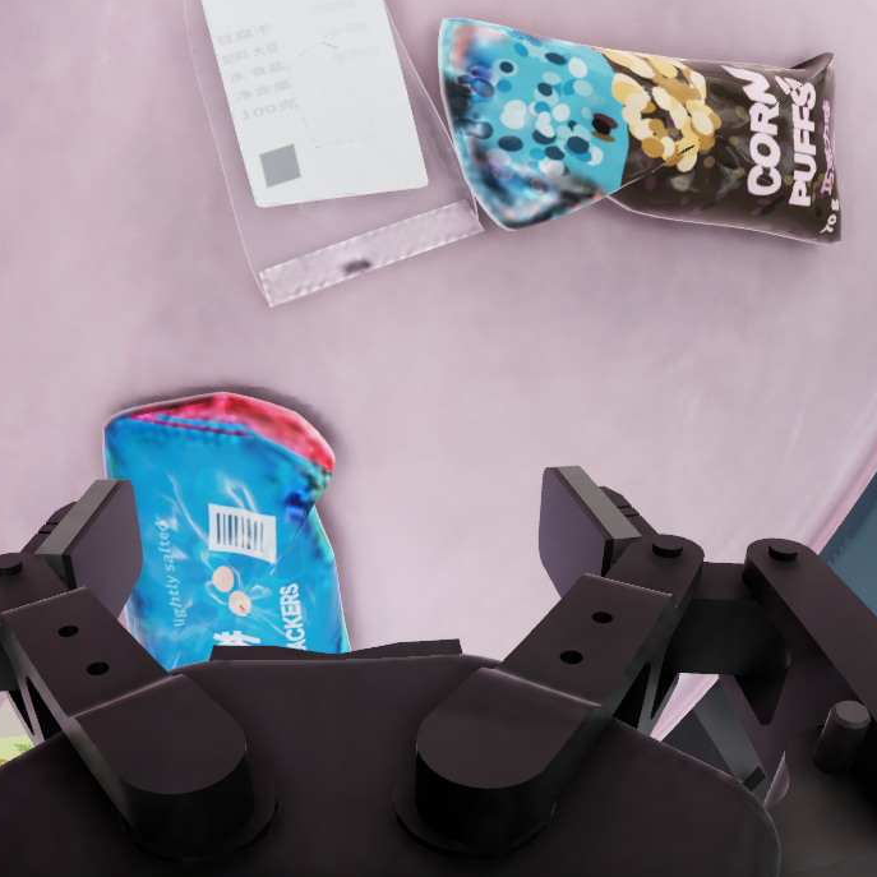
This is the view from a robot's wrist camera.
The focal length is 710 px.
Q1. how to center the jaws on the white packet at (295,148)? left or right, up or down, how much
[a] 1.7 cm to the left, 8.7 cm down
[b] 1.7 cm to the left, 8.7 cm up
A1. b

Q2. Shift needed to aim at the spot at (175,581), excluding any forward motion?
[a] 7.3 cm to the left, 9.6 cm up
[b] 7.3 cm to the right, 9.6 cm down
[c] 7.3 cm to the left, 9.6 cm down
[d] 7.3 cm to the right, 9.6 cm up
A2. c

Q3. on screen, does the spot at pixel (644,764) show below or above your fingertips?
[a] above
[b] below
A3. b

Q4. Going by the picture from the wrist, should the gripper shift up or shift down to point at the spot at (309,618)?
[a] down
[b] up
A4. a

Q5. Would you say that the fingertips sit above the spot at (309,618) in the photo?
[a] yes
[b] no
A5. a

